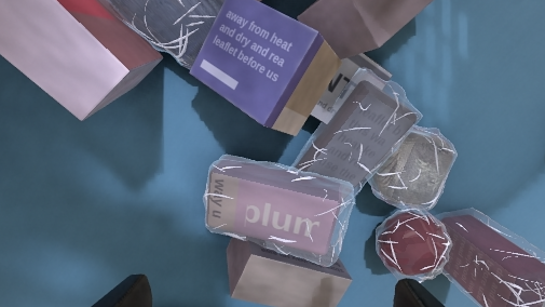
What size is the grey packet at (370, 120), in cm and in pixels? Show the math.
Actual span ~ 5.1 cm
Edges: (331, 177), (397, 83)
Span in pixels = sqrt((397 - 331)**2 + (177 - 83)**2) = 115 px
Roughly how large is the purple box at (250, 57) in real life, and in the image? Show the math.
Actual span ~ 5.1 cm
Edges: (207, 36), (322, 94)
Span in pixels = sqrt((322 - 207)**2 + (94 - 36)**2) = 129 px
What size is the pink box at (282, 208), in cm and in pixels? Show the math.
Actual span ~ 6.7 cm
Edges: (206, 187), (347, 227)
Span in pixels = sqrt((347 - 206)**2 + (227 - 187)**2) = 147 px
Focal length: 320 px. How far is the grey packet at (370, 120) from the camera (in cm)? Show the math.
Distance = focal length * actual span / span in pixels = 320 * 5.1 / 115 = 14.2 cm
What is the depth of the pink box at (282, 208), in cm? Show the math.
Distance = focal length * actual span / span in pixels = 320 * 6.7 / 147 = 14.6 cm
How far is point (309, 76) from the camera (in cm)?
11.6
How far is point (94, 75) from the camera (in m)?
0.081
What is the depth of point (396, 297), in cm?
10.0
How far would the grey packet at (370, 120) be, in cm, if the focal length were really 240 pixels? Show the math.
Distance = focal length * actual span / span in pixels = 240 * 5.1 / 115 = 10.6 cm
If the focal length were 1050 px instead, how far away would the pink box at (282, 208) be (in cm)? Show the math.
Distance = focal length * actual span / span in pixels = 1050 * 6.7 / 147 = 47.9 cm
